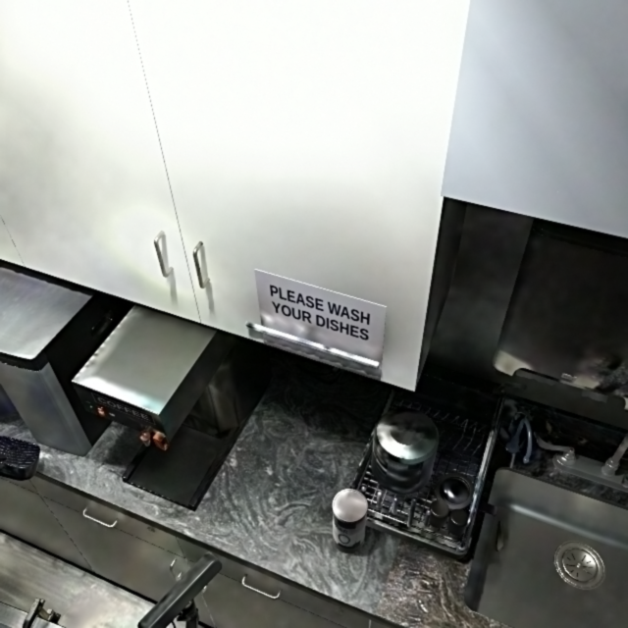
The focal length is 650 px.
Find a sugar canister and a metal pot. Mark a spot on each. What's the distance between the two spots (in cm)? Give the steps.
Sugar canister: pixel (353, 511), depth ≈ 141.7 cm
Metal pot: pixel (399, 452), depth ≈ 145.9 cm
Difference across the image ≈ 16.0 cm
Depth difference = 145.9 - 141.7 = 4.2 cm
Total distance = √(difference across the image² + depth difference²) = √(16.0² + 4.2²) = 16.5 cm
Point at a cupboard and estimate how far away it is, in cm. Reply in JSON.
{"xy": [40, 524], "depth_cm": 212.6}
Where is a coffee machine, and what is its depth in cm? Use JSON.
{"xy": [127, 377], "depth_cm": 134.5}
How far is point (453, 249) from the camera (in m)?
1.316
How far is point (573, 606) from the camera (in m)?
1.584
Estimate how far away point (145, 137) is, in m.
1.095
